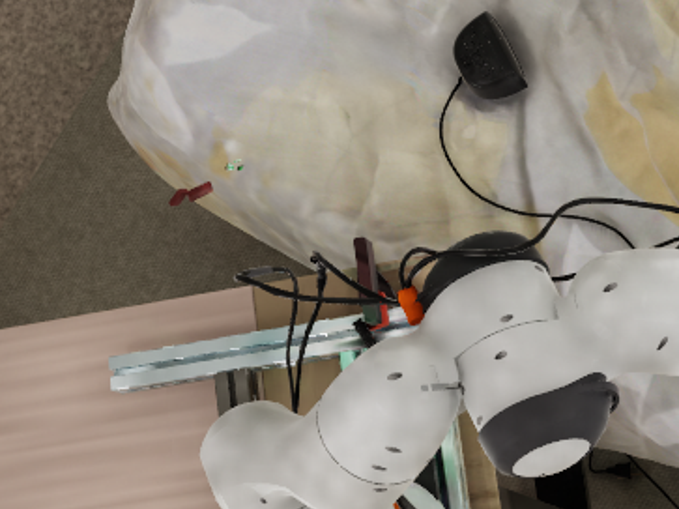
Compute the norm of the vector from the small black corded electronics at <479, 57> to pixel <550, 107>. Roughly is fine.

around 0.1 m

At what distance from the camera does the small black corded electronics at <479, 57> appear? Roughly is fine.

around 2.5 m

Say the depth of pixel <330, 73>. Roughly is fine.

around 2.6 m

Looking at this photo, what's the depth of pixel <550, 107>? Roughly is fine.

around 2.5 m

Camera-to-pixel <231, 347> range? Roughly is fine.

around 2.5 m

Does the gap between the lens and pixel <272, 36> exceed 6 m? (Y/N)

N

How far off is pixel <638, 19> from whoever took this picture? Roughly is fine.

around 2.5 m

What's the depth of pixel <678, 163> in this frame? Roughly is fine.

around 2.5 m

